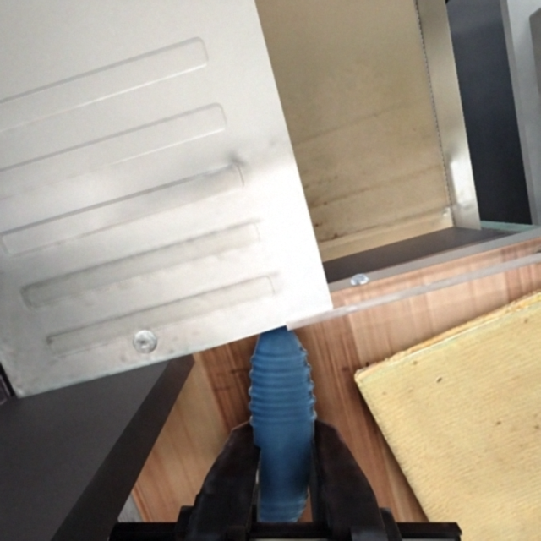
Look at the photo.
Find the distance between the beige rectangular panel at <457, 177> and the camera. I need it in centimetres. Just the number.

19.4

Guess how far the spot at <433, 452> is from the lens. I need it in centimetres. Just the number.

13.3

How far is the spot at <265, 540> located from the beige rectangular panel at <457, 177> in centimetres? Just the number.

19.4

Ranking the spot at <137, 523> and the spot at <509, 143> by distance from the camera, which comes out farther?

spot at <509, 143>

